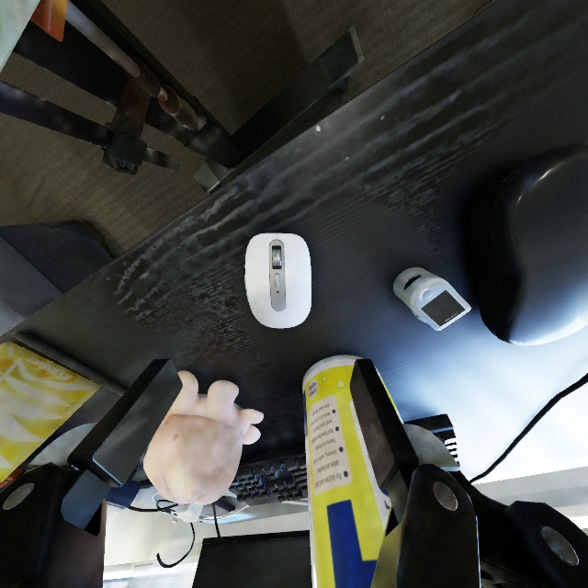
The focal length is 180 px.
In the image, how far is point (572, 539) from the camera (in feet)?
0.12

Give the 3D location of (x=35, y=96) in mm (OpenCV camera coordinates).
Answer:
(-194, -148, 131)

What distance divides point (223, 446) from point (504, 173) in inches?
14.97

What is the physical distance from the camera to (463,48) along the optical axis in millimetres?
108

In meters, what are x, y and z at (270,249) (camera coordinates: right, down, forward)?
(-0.019, -0.037, 0.145)

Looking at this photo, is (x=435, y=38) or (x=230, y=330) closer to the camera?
(x=230, y=330)

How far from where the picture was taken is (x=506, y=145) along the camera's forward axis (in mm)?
130

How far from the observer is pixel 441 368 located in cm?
24.1

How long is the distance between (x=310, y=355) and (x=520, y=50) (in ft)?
0.94

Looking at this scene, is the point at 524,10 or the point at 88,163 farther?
the point at 88,163

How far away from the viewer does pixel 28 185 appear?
770 millimetres

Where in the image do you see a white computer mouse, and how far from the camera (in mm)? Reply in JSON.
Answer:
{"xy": [281, 272], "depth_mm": 146}

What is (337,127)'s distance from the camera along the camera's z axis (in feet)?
0.41

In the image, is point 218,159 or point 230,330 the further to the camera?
point 218,159

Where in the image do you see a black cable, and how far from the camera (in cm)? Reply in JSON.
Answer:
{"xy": [525, 434], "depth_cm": 31.2}

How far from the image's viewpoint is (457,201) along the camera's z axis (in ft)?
0.48

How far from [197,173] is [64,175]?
0.64 m

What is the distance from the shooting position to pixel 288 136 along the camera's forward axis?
0.70 meters

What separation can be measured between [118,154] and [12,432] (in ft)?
1.04
